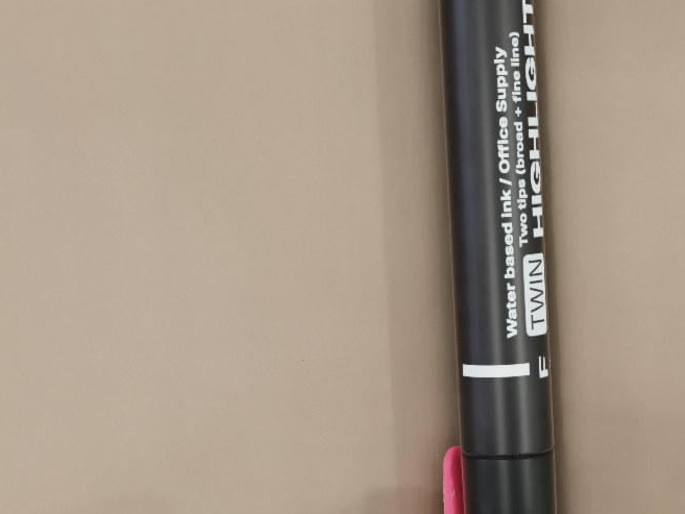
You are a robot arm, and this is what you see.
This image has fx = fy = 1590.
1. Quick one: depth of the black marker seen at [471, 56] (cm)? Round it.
17
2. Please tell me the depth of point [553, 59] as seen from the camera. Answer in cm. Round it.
18
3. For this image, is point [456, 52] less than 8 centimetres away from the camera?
no
